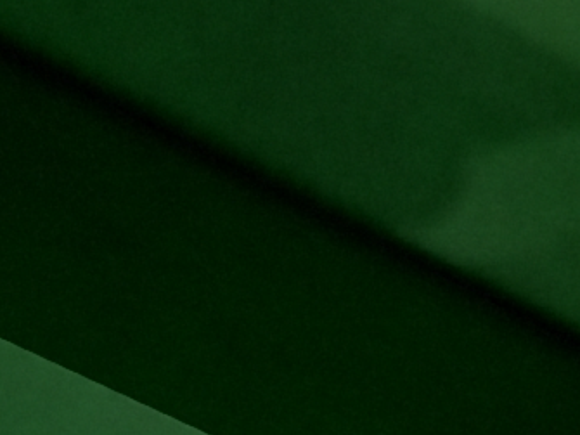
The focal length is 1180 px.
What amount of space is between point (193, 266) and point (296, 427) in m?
0.034

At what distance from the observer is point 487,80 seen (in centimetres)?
21.0

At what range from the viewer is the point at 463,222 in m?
0.224

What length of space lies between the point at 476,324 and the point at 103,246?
0.256ft

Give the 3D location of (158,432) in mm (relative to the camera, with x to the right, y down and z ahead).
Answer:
(-18, 29, 157)

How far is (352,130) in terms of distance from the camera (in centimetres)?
21.6

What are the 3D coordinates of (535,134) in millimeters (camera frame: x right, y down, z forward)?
(44, -15, 215)

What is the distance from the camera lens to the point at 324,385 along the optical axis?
0.590 ft

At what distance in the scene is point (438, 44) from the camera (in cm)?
20.8

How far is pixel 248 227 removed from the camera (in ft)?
0.678

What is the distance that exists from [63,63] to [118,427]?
0.266ft

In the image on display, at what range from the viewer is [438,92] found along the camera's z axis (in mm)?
212

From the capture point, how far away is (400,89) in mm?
212

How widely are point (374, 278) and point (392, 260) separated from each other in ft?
0.034

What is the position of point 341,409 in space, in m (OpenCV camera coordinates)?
(0.008, 0.029, 0.177)

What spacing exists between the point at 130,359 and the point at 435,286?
82mm

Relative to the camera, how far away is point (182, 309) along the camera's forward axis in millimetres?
177

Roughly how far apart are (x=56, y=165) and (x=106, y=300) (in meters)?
0.032
